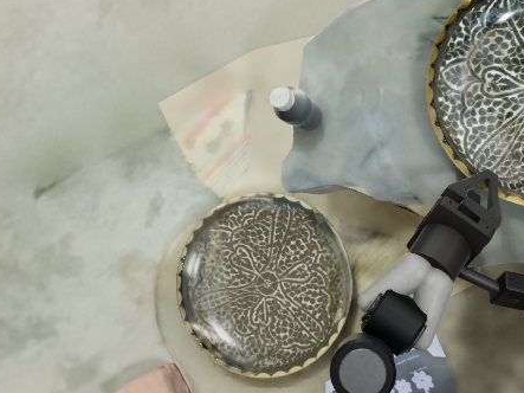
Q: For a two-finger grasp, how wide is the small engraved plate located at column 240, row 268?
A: ~28.1 cm
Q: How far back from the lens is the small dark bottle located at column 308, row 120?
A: ~90.7 cm
